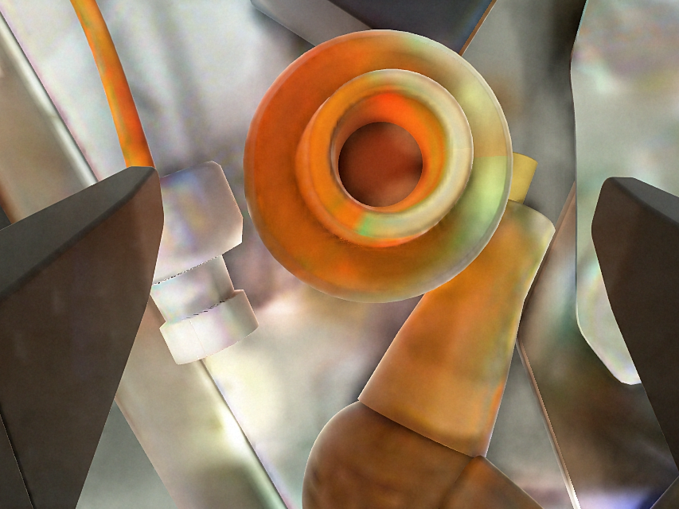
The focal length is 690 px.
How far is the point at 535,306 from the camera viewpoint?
18.3 centimetres

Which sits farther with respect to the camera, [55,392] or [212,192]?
[212,192]

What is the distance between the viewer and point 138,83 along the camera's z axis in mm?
184

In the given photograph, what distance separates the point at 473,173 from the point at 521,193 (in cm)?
7.2

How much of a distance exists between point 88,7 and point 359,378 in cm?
11.5

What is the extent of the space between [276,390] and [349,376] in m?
0.020

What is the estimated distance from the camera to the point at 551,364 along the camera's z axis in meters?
0.184

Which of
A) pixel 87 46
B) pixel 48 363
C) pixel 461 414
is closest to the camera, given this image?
pixel 48 363

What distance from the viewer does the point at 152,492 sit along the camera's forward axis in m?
0.849

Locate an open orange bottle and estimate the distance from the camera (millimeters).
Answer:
(363, 201), 100 millimeters

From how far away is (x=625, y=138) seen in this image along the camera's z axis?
16.9 centimetres

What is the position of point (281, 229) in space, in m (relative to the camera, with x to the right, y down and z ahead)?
(-0.008, -0.004, 0.099)

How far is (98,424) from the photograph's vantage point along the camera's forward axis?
3.52 inches

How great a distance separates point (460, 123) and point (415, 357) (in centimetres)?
8.4

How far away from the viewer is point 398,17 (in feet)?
0.451

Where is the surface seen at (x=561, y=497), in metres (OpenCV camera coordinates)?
(0.061, 0.067, 0.191)

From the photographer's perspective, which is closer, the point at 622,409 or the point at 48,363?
the point at 48,363

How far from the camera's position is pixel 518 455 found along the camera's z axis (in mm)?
190
